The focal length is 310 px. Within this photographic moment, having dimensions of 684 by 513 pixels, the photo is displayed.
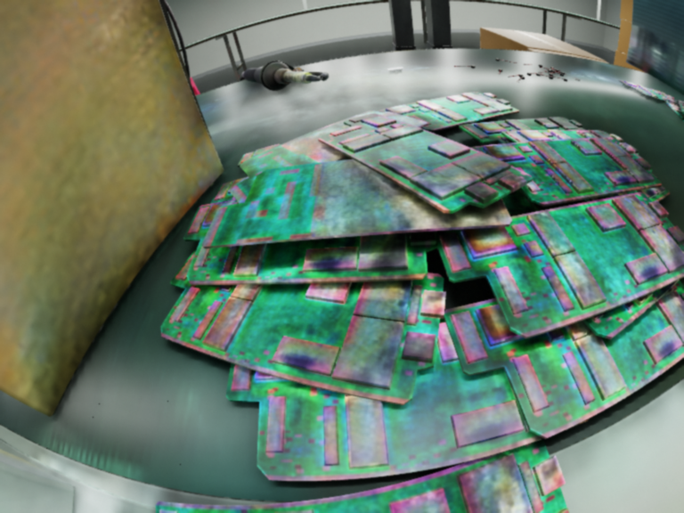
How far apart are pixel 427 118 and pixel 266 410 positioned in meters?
0.153

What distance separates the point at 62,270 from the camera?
0.075 m

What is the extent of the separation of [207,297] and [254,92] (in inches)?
9.63

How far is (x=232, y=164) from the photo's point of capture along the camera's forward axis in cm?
15.9

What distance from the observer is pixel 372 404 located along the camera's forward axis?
0.062m

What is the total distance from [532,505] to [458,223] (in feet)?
0.240

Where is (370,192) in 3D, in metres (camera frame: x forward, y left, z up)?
(0.093, -0.009, 0.020)

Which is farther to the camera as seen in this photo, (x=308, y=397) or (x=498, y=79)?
(x=498, y=79)

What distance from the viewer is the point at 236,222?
93 millimetres

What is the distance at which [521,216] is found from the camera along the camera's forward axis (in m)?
0.084

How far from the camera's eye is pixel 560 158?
0.095m

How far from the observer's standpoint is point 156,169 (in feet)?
0.358

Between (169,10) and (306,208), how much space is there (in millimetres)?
122

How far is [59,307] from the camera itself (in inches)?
2.90

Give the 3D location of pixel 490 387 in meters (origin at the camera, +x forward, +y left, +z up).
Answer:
(0.061, -0.034, -0.030)

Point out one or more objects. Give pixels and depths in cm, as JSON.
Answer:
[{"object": "piled circuit board", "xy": [549, 165], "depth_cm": 9.5}]

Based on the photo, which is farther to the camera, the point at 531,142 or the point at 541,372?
the point at 531,142

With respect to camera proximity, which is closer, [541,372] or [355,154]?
[541,372]
